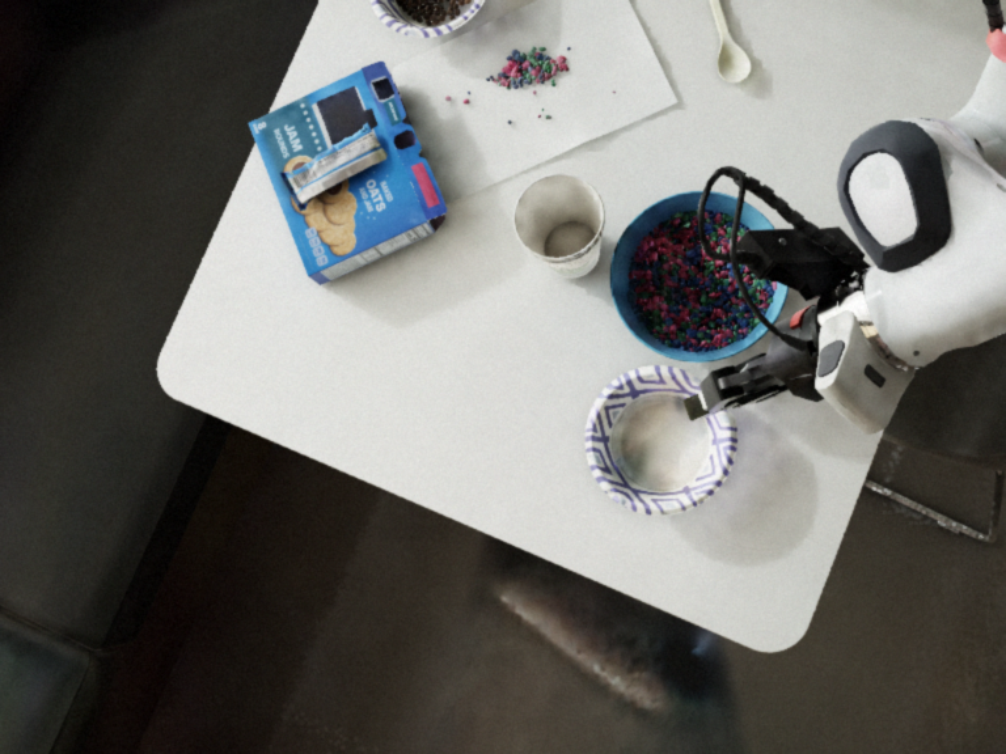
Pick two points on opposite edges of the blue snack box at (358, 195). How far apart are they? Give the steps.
Physical size: about 20.2 cm
Opposite edges: (315, 91), (383, 256)
Size in the image = sqrt((383 - 315)^2 + (256 - 91)^2) = 178 px
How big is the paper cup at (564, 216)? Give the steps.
Physical size: about 8.9 cm
Opposite edges: (513, 216), (604, 216)
Size in the image = 604 - 513 = 91 px
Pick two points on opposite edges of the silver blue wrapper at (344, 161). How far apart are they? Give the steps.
Physical size: about 11.2 cm
Opposite edges: (289, 193), (378, 142)
Size in the image = sqrt((378 - 289)^2 + (193 - 142)^2) = 103 px
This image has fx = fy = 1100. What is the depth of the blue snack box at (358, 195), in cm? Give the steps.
Depth = focal length * physical size / size in the image = 1100 * 20.2 / 178 = 124.8 cm
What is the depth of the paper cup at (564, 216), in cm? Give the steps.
Depth = focal length * physical size / size in the image = 1100 * 8.9 / 91 = 107.6 cm
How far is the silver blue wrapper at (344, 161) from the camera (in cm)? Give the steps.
Depth = focal length * physical size / size in the image = 1100 * 11.2 / 103 = 119.6 cm
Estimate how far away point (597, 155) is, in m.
1.20
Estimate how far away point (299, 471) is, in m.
1.98
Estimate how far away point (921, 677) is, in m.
1.75
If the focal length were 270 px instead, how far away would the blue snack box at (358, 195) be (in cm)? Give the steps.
Depth = focal length * physical size / size in the image = 270 * 20.2 / 178 = 30.6 cm
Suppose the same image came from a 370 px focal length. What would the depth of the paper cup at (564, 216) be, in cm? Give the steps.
Depth = focal length * physical size / size in the image = 370 * 8.9 / 91 = 36.2 cm
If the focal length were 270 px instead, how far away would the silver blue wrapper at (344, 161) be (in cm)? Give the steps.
Depth = focal length * physical size / size in the image = 270 * 11.2 / 103 = 29.4 cm
